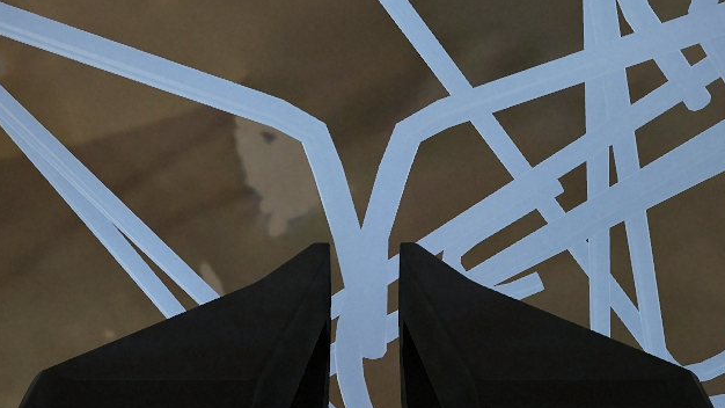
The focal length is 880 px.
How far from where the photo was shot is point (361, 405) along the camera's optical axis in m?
0.152

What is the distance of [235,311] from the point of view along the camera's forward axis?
0.095 meters

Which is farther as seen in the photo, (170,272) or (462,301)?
(170,272)

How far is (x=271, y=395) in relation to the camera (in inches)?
3.13

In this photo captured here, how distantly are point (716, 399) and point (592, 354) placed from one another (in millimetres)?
153

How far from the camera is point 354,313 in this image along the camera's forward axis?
0.143 meters

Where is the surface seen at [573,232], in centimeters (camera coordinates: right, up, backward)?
(4.1, -0.6, -17.1)

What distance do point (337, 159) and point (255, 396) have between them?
0.065 metres

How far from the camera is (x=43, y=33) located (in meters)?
0.121

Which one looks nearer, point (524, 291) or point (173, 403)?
point (173, 403)

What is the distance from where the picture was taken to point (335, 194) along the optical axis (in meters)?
0.132

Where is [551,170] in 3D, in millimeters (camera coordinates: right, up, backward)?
(37, 6, -173)

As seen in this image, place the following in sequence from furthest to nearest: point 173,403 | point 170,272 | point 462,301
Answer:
point 170,272, point 462,301, point 173,403

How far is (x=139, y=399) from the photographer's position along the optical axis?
6.9 cm

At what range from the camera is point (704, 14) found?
0.395 feet

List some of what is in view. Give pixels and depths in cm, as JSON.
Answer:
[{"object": "blue hanger", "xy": [546, 237], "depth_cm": 17.2}]

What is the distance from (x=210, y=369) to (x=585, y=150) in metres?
0.114

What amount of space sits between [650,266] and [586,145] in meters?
0.037
